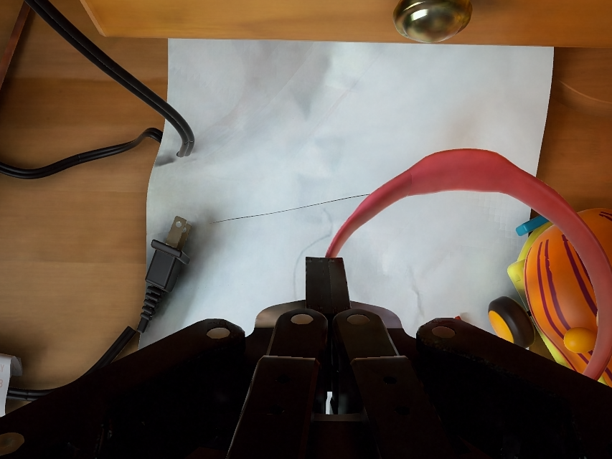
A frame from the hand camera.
[INFO] point-to-point distance point (595, 257)–the red band located at (415, 181): 6 centimeters.
[INFO] point-to-point distance point (90, 301)–point (593, 442): 29 centimeters.
[INFO] point-to-point distance point (528, 88)–point (499, 412): 26 centimeters.
[INFO] point-to-point distance point (156, 436)–point (194, 345): 2 centimeters.
[INFO] camera depth of the red band located at (415, 181): 19 centimeters.
